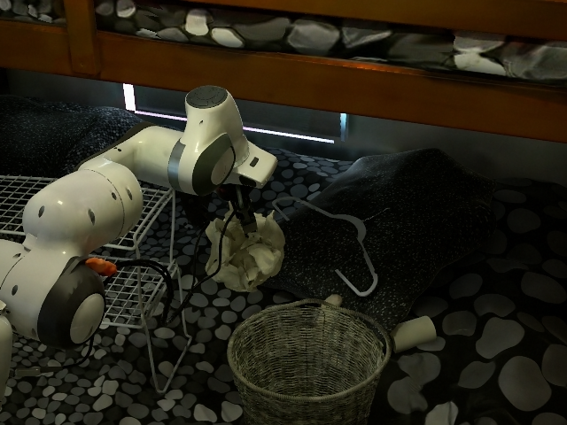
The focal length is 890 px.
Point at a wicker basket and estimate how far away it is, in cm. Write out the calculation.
Location: (301, 413)
Endpoints: (228, 361), (387, 361)
Apparent size = 387 - 228 = 159 px
Actual size ≈ 27.9 cm
Depth = focal length * actual size / apparent size = 890 * 27.9 / 159 = 156.2 cm
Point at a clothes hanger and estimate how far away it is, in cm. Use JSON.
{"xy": [361, 232], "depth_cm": 211.7}
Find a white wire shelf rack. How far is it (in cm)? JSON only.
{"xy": [156, 385], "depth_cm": 188.2}
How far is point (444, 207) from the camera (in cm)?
222.8
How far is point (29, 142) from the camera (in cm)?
261.4
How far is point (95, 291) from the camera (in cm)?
113.2
